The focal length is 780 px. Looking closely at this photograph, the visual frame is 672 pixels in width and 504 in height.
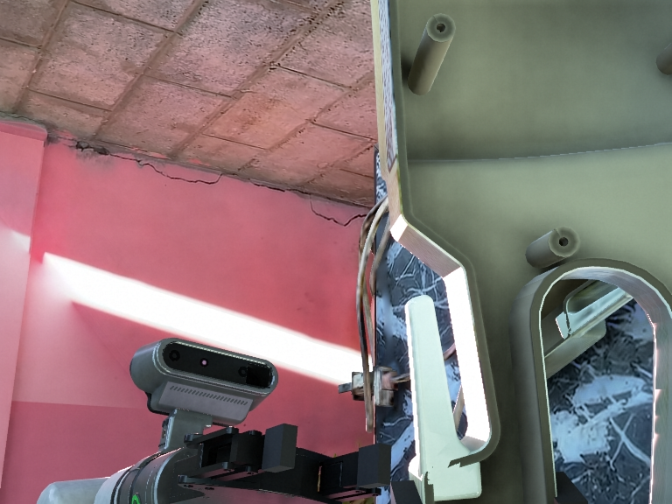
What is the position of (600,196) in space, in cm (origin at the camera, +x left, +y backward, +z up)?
(-7.1, -20.9, 1.5)

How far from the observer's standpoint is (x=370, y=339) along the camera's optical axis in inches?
26.10

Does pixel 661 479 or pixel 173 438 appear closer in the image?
pixel 661 479

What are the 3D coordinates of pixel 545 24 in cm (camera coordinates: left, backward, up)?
(-6.6, -24.6, 7.2)

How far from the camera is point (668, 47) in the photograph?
0.221 meters

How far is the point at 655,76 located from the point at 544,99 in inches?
1.27

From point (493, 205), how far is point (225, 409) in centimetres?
36.4

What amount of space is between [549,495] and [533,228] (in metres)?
0.070

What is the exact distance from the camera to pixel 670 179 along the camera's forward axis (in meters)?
0.206

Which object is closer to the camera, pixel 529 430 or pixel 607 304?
pixel 529 430

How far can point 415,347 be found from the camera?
18.4cm

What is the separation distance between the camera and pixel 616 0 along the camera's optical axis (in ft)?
0.787

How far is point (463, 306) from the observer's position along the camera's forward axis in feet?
0.633

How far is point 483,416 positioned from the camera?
0.187m

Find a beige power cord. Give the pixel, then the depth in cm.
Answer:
(360, 388), 57.0 cm

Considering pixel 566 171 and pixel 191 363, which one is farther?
pixel 191 363

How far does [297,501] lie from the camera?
1.291 feet

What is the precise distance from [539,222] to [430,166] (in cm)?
3.3
